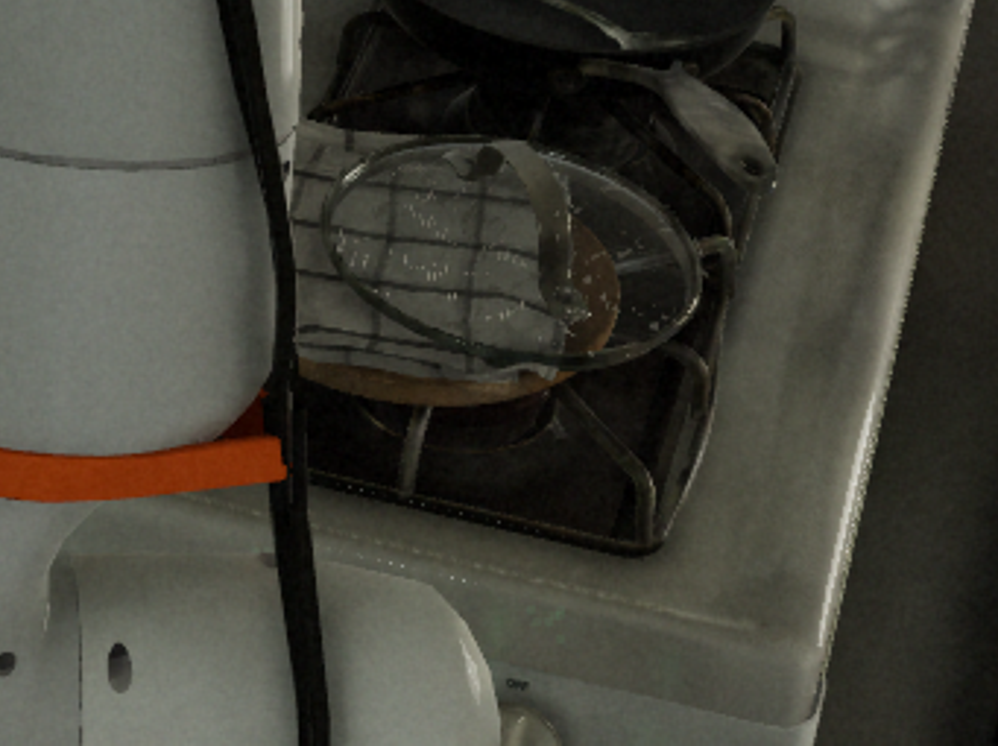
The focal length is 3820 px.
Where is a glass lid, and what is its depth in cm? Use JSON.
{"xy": [475, 250], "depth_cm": 162.8}
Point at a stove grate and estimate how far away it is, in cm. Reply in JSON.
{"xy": [727, 270], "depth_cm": 173.7}
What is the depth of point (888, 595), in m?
2.460
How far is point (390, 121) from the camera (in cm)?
188.7
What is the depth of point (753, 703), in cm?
153.2
